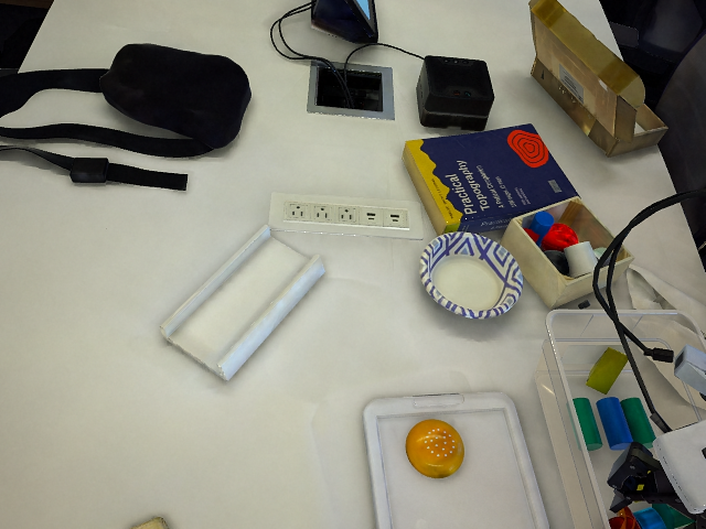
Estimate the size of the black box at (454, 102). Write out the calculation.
True span ≈ 13.6 cm
Edges: (452, 128), (458, 58)
Span in pixels = √((458 − 452)² + (128 − 58)²) = 70 px
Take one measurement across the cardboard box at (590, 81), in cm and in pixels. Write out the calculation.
True span ≈ 32.6 cm
Edges: (530, 17), (650, 146)
Span in pixels = √((650 − 530)² + (146 − 17)²) = 176 px
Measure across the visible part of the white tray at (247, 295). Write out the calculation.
True span ≈ 11.1 cm
Edges: (215, 273), (275, 326)
Span in pixels = √((275 − 215)² + (326 − 273)²) = 80 px
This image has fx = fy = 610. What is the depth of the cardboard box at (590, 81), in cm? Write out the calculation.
Depth = focal length × true span ÷ span in pixels = 610 × 32.6 ÷ 176 = 113.0 cm
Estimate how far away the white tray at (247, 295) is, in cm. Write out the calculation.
Depth = focal length × true span ÷ span in pixels = 610 × 11.1 ÷ 80 = 84.6 cm
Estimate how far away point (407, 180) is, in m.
1.02
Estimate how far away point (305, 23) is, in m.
1.26
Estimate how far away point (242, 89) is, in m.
1.04
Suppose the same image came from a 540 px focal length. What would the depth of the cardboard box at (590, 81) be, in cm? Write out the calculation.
Depth = focal length × true span ÷ span in pixels = 540 × 32.6 ÷ 176 = 100.0 cm
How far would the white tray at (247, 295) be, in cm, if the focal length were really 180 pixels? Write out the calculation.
Depth = focal length × true span ÷ span in pixels = 180 × 11.1 ÷ 80 = 25.0 cm
